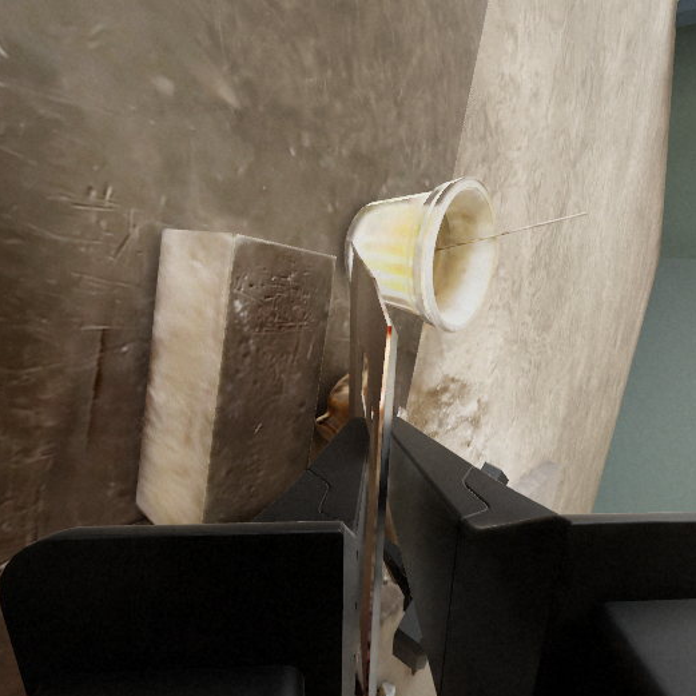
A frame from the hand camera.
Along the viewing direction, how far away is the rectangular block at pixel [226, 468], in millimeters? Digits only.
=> 203
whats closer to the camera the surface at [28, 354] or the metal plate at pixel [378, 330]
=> metal plate at pixel [378, 330]
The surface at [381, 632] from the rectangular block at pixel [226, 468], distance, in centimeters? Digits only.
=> 42.7
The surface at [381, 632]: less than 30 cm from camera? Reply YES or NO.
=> NO
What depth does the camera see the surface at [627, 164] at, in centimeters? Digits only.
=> 134.4
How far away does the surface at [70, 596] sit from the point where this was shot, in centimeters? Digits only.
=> 3.6
